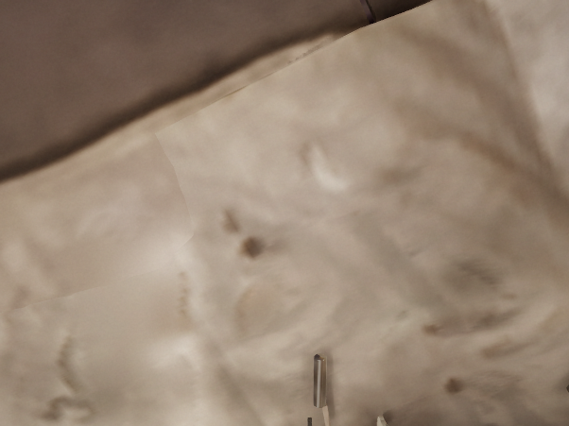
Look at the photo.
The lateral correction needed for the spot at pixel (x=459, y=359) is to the right.
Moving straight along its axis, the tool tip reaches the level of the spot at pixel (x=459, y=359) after 0.4 in.
